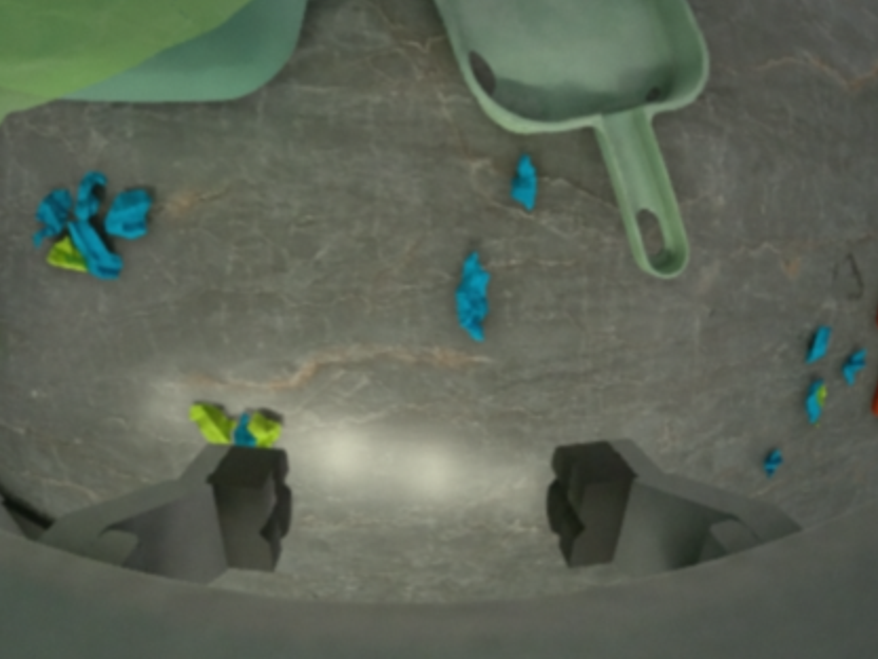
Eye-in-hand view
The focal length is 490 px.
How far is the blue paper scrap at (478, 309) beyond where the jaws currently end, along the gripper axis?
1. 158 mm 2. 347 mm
1
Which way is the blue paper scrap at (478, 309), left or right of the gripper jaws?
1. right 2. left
1
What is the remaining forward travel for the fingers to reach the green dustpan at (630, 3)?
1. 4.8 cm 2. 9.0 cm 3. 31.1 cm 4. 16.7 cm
4
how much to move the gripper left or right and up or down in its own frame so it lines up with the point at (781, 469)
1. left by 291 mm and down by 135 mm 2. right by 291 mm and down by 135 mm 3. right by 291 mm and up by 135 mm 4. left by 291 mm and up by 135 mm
2
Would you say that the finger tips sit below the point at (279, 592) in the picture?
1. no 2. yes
1
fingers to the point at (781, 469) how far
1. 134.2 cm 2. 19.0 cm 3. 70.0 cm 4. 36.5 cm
4
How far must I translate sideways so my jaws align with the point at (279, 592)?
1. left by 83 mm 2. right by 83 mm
1
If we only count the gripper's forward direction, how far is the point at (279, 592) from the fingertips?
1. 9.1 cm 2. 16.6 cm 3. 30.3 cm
2
